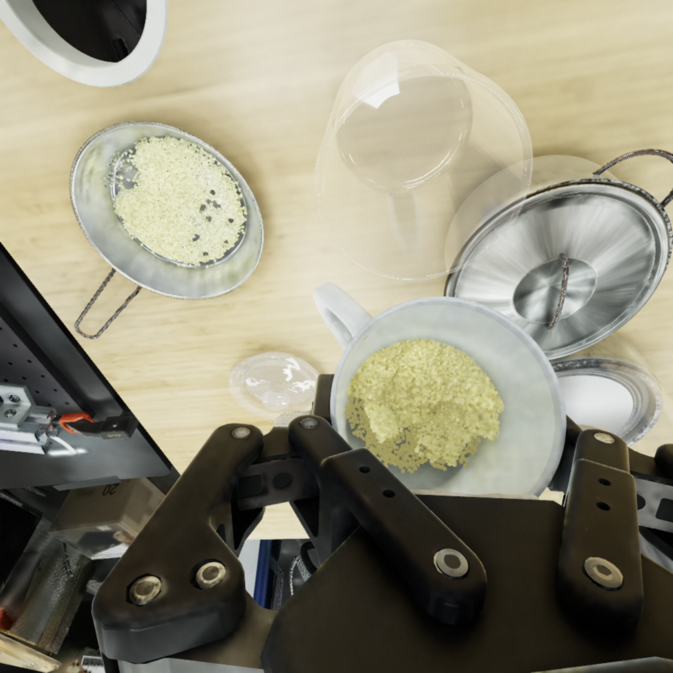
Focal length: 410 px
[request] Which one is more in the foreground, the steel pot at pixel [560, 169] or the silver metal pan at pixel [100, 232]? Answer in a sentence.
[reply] That would be the steel pot.
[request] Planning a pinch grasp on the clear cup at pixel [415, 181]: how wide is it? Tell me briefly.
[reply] About 8.4 cm across.
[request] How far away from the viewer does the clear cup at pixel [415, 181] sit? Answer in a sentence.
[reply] The depth is 25.4 cm.
